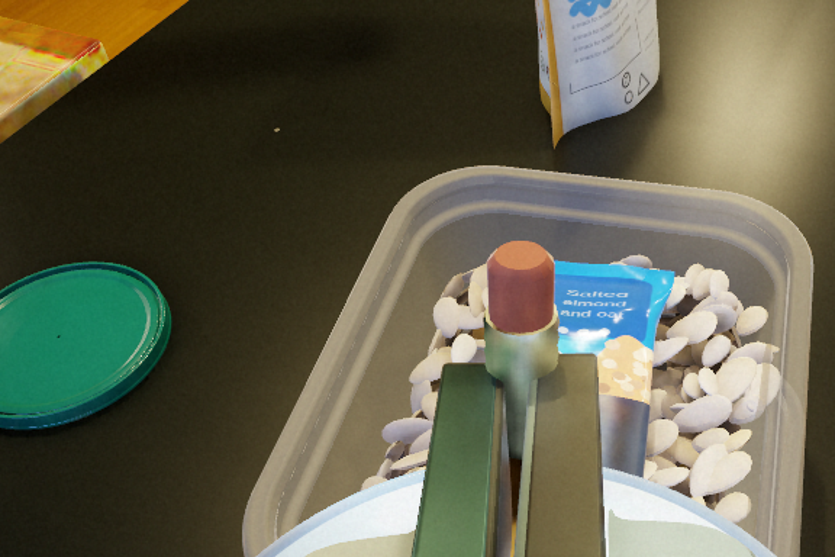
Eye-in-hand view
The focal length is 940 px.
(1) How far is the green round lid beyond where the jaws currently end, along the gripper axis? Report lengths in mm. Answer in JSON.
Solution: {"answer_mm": 241}
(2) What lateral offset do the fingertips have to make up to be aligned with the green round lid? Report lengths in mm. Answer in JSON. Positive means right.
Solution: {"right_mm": -174}
